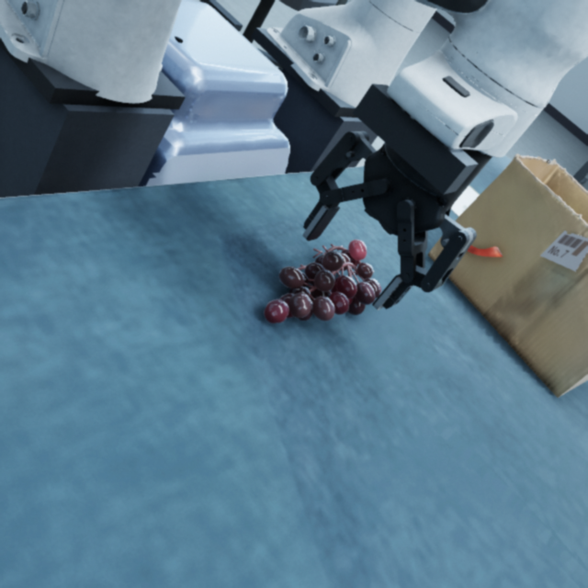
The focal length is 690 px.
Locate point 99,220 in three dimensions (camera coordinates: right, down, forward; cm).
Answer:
(-15.6, -5.9, 55.7)

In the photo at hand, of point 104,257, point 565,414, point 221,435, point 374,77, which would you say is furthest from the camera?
point 374,77

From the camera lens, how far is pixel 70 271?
0.496 m

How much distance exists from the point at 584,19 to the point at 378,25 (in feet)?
1.985

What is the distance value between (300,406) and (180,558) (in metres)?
0.170

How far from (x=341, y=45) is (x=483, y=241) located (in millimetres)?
416

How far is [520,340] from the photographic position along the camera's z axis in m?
0.781

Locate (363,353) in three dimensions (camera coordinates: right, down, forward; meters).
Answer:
(0.062, 0.053, 0.622)

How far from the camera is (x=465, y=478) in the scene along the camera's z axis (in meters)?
0.569

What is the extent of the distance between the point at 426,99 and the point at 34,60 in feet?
1.297

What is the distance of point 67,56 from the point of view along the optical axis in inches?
25.81

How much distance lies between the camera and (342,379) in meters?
0.576

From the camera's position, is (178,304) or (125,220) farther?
(125,220)

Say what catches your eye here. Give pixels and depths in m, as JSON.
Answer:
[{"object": "dark red grapes", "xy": [352, 300], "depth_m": 0.646}]

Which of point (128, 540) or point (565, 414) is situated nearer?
point (128, 540)

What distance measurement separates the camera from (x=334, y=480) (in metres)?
0.487

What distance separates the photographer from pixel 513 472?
612 mm

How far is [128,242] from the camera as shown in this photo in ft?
1.824
